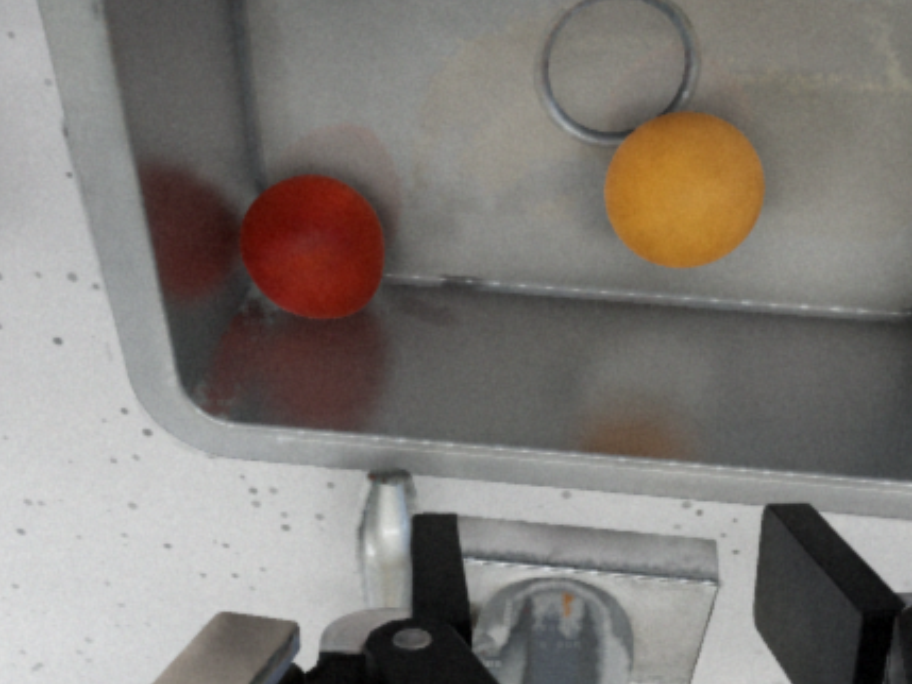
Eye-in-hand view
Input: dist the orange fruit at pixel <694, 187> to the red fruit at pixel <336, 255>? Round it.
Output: 4 in
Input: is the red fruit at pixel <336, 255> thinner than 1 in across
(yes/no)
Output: no
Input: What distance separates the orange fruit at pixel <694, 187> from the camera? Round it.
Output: 10 in
